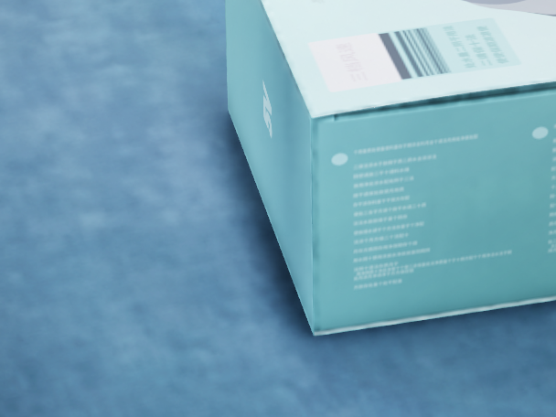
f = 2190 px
Between the teal green product box at pixel x=531, y=113 and the spot at x=189, y=2, how much farther out is the latter?
248 millimeters
Any idea how far the teal green product box at pixel x=531, y=113 is from the spot at x=274, y=362?
127 millimeters
What distance is the spot at x=57, y=124 from the camera at?
922 millimeters
